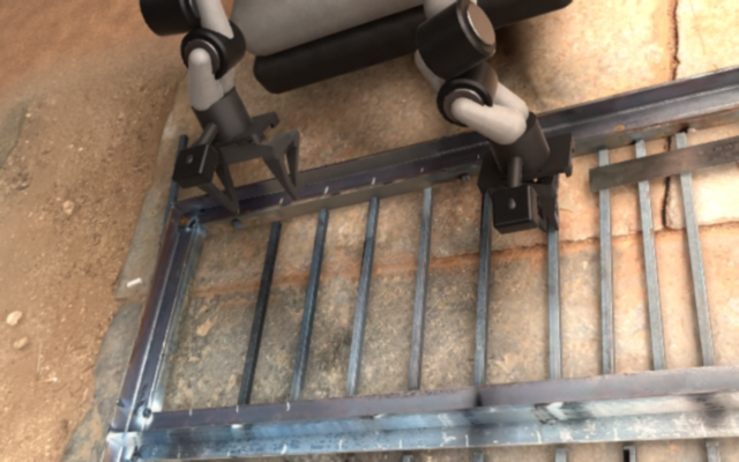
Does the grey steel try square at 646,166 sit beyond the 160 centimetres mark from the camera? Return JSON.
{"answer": false}
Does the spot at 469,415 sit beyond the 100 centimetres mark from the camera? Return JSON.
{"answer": false}
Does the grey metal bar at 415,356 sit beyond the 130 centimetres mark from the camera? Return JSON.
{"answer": false}
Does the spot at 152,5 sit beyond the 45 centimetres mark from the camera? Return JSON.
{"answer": true}
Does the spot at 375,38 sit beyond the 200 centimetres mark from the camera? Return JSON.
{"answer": false}
